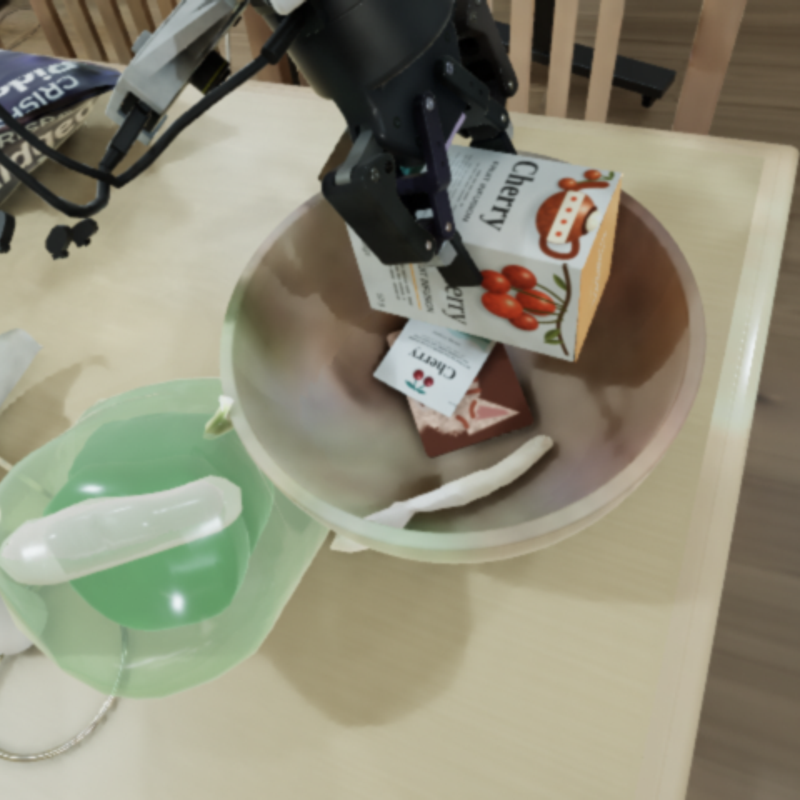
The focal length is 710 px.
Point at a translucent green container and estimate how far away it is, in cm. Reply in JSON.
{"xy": [150, 574], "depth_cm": 34.2}
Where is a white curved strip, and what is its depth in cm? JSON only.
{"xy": [469, 489], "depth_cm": 44.6}
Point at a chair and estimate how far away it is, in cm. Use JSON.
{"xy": [700, 89], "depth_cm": 68.8}
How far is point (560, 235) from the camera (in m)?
0.351
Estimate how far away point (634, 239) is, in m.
0.436
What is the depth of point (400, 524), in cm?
42.7
